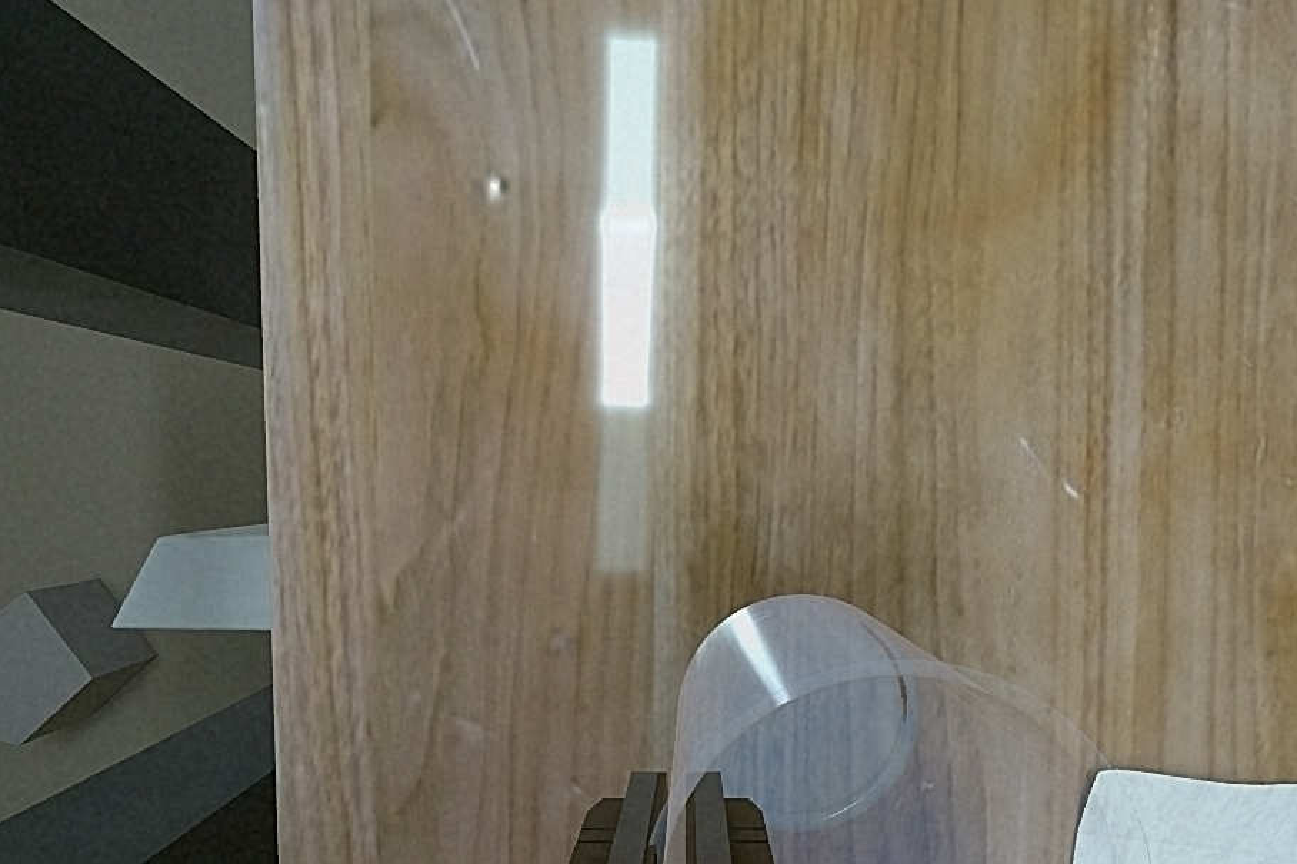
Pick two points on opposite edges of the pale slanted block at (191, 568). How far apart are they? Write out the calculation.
Real span ≈ 10.5 cm
Edge pixels: (191, 532), (191, 629)
Span in pixels = 629 - 532 = 97 px
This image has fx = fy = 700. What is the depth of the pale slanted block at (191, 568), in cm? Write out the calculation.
Depth = focal length * real span / span in pixels = 700 * 10.5 / 97 = 75.8 cm
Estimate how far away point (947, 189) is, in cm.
19.0
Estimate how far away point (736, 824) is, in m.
0.119
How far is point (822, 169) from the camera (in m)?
0.189
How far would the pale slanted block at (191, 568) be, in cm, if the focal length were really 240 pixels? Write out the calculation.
Depth = focal length * real span / span in pixels = 240 * 10.5 / 97 = 26.0 cm
